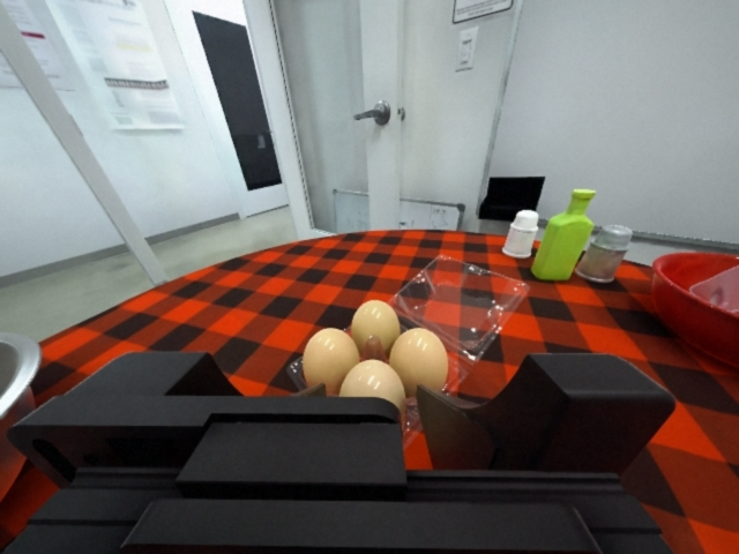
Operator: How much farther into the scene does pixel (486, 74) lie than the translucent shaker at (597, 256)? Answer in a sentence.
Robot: My estimate is 594 mm.
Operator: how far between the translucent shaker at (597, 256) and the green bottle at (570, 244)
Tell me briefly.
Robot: Close to 50 mm.
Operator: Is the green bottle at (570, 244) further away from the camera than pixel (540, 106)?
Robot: no
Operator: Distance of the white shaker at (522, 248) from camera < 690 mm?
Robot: yes
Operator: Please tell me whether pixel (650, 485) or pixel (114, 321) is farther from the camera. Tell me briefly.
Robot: Pixel (114, 321), I'd say.
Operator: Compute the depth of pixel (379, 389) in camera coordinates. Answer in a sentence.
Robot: Pixel (379, 389) sits about 132 mm away.
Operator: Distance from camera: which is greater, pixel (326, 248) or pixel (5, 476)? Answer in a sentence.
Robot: That's pixel (326, 248).
